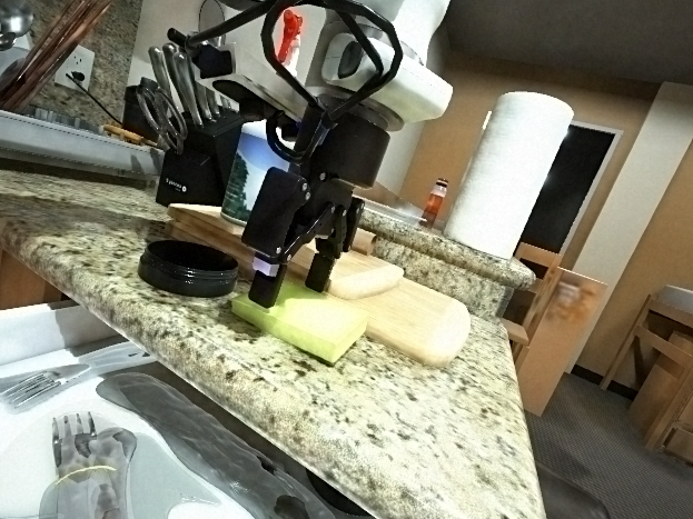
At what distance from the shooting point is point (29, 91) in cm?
50.5

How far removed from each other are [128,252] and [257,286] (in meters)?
0.21

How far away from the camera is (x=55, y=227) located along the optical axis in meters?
0.37

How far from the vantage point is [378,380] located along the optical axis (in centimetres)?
28.7

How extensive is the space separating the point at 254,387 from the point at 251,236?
4.13 inches

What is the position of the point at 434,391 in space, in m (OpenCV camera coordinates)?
(0.079, 0.118, 0.301)

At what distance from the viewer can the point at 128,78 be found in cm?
99.0

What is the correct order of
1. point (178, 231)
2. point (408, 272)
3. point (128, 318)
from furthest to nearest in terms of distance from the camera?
1. point (408, 272)
2. point (178, 231)
3. point (128, 318)

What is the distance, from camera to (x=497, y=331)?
571 millimetres

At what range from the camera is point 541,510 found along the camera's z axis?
20.8 centimetres

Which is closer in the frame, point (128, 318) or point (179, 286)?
point (128, 318)

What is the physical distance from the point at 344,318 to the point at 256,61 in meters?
0.22

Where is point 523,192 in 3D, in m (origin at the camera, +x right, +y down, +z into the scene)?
(0.311, -0.118, 0.589)

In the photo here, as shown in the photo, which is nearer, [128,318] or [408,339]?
[128,318]

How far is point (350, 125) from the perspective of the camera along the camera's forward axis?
246 mm

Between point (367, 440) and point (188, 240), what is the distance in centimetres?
36.9

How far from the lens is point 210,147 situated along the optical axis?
0.59m
